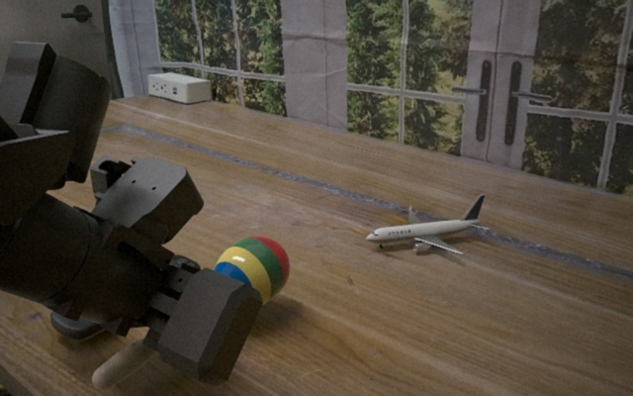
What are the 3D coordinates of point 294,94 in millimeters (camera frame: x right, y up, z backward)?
(-44, 206, -1161)

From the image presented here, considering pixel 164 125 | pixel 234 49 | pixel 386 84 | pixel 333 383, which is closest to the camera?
pixel 333 383

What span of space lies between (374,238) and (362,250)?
20 mm

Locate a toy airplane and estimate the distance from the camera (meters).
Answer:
(418, 229), 0.642 meters

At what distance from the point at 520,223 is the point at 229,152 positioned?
0.470 m

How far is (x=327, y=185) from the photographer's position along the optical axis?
2.701 ft

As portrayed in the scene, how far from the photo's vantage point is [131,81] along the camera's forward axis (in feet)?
4.642

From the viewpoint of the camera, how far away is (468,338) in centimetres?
48.9

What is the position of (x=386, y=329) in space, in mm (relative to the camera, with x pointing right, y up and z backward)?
(60, -112, -498)

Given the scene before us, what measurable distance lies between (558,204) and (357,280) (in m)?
0.360

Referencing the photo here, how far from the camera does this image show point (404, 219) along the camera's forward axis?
2.361 feet

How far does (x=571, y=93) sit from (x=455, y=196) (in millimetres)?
232

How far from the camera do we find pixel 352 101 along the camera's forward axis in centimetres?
107.6

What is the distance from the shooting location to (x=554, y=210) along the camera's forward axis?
30.00 inches

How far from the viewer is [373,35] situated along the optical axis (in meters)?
1.010

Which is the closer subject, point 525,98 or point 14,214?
point 14,214

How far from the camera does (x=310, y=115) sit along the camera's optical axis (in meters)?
1.155

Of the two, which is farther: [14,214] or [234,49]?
[234,49]

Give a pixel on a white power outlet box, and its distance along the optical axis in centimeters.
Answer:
(160,86), 130.5 centimeters
